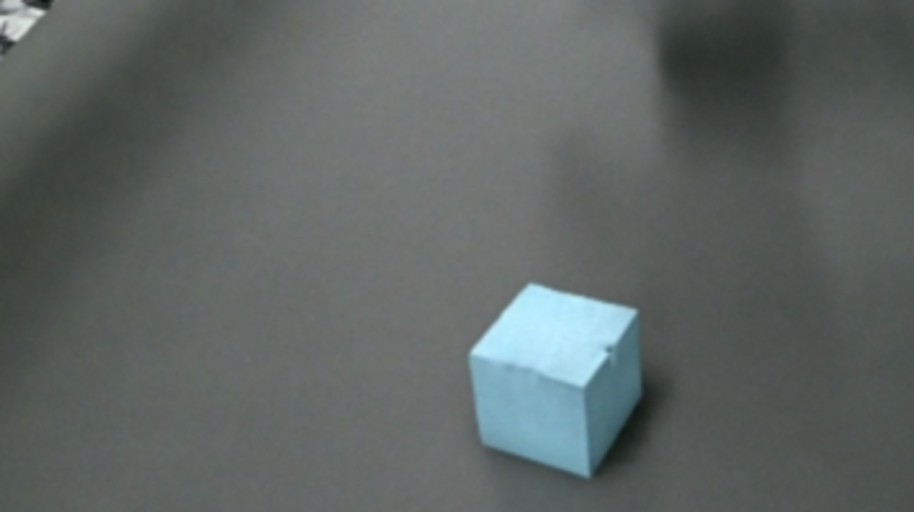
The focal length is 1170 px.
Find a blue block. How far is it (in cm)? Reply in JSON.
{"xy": [554, 402], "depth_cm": 53.4}
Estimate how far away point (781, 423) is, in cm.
57.1
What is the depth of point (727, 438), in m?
0.566
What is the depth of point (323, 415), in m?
0.603
